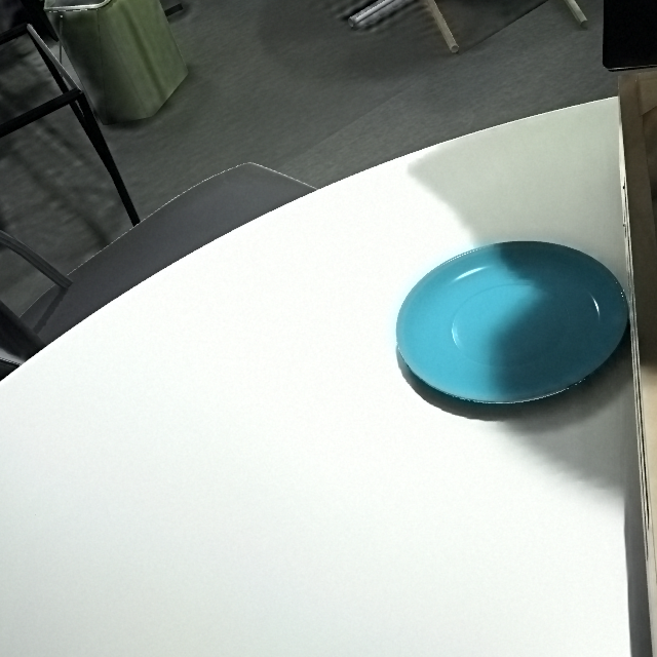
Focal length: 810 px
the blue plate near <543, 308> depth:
359 millimeters.
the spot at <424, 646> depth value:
268 millimeters.
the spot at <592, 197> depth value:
409 millimeters.
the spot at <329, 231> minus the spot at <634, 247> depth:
147 millimeters.
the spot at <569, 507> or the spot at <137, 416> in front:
The spot at <569, 507>.
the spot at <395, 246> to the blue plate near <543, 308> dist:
94 millimeters.
